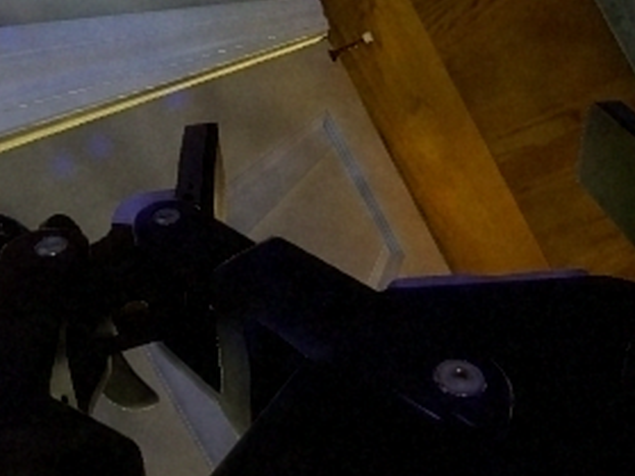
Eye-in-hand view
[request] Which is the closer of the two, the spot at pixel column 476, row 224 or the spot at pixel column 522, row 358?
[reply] The spot at pixel column 522, row 358.
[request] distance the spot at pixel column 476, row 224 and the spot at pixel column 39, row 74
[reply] 929 mm.
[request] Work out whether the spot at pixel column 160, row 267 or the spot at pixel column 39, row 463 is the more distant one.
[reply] The spot at pixel column 160, row 267.
